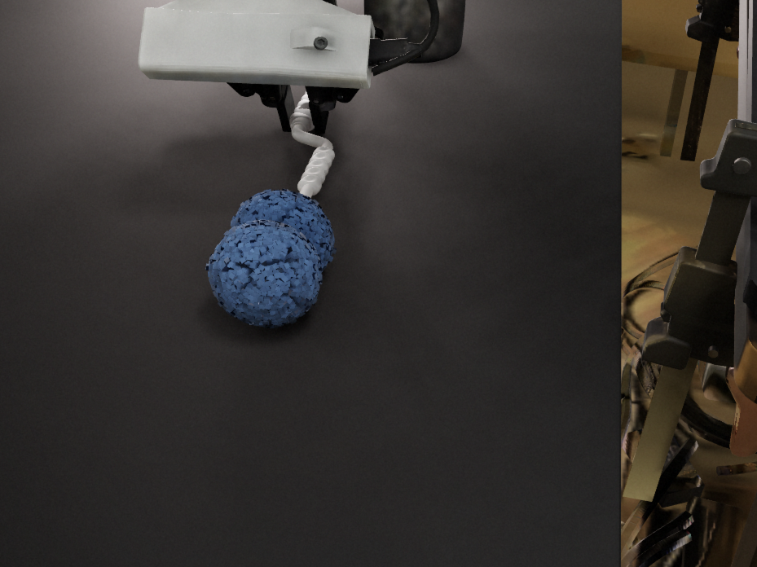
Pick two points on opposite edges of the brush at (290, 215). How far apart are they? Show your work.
Physical size ~ 5.4 cm
Edge pixels: (254, 195), (334, 241)
Apparent size = sqrt((334 - 254)**2 + (241 - 195)**2) = 92 px
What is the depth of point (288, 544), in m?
0.40
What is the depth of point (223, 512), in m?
0.41
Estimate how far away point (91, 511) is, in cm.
41.4
